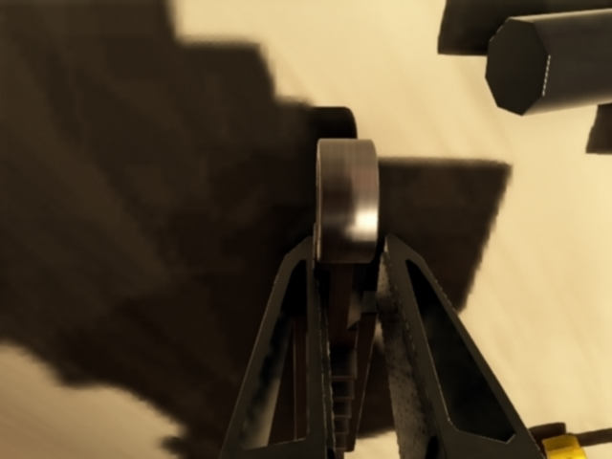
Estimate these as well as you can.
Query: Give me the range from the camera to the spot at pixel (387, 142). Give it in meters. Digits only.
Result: 0.11
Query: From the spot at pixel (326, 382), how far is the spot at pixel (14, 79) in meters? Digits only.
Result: 0.07
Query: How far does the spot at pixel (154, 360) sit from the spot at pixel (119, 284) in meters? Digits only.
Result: 0.03
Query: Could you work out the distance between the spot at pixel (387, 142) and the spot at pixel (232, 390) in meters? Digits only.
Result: 0.09
